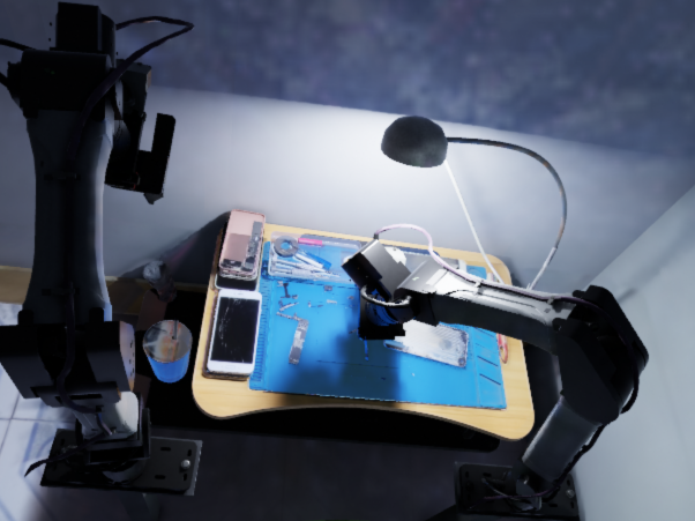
Q: Check if the gooseneck lamp at (403, 146) is closer to camera than pixel (57, 247). (Y/N)
A: N
Q: The shiny cup at (163, 357) — depth, in centimetres? Round it.
A: 110
Q: Let me check the distance from the blue repair mat at (331, 363) to the shiny cup at (163, 357). Answer in centimetres. Round it.
A: 33
Q: Which is farther from the spot the photo was taken from, pixel (91, 287) or the blue repair mat at (331, 363)?
A: blue repair mat at (331, 363)
Q: The clear plastic tool box at (328, 253) closer than 240 cm to the lens? (Y/N)
A: Y
Q: So how far away from us is the white phone at (229, 324) in this picture, in centimetres? Round it.
A: 99
Q: checking depth order, pixel (293, 292) or pixel (432, 302) nearer the camera?
A: pixel (432, 302)
